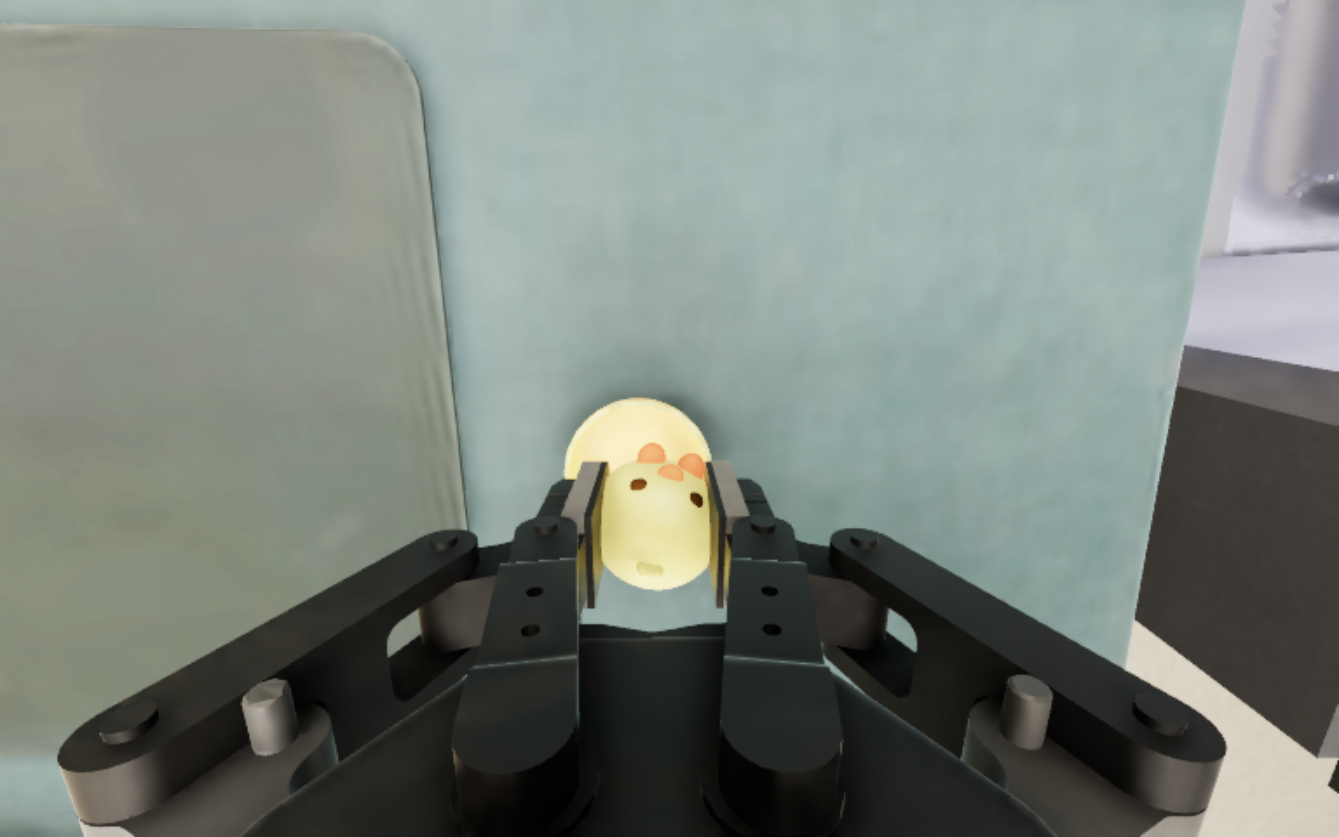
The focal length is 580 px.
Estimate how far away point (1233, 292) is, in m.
0.551
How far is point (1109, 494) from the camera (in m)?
0.211
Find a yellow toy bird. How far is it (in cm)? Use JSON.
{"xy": [640, 497], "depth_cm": 13.8}
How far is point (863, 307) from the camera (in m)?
0.190
